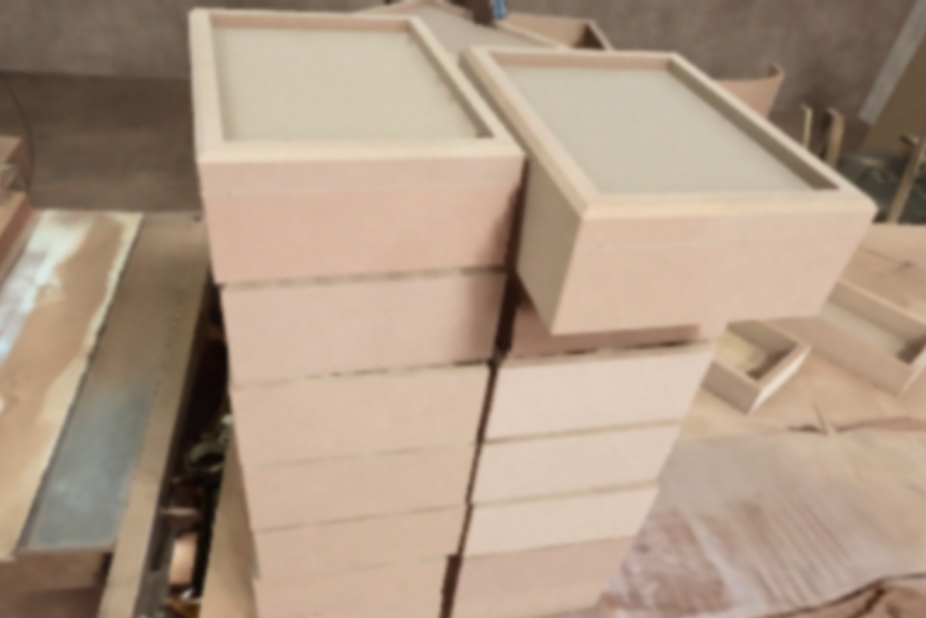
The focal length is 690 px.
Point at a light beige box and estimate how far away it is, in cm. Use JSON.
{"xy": [287, 149], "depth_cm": 26.1}
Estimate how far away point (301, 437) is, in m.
0.36
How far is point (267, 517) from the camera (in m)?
0.40
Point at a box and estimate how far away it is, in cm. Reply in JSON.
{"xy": [289, 413], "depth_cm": 34.8}
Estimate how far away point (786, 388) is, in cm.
82.6
